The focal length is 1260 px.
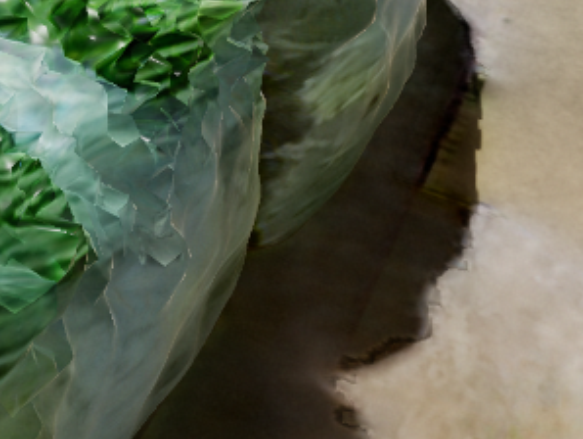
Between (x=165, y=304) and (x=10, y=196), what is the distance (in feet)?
0.65

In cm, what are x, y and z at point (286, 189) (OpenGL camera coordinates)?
(-0.5, 3.4, -140.4)

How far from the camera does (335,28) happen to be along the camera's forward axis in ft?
4.05

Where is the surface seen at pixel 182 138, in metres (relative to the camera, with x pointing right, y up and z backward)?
(-0.088, 0.066, -1.027)

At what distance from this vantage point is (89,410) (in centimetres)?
100.3

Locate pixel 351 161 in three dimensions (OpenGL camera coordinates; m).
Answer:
(0.070, 0.067, -1.465)

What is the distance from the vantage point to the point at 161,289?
100.6cm

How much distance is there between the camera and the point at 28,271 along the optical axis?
85.8 cm

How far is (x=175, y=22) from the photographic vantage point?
1.03 meters

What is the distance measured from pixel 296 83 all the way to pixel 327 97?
0.05 meters

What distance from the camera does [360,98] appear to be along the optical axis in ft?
4.48

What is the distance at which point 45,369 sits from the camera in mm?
896

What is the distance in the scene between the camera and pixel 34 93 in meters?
0.92

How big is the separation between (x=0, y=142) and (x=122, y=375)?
0.23 m

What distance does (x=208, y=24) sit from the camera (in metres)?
1.03
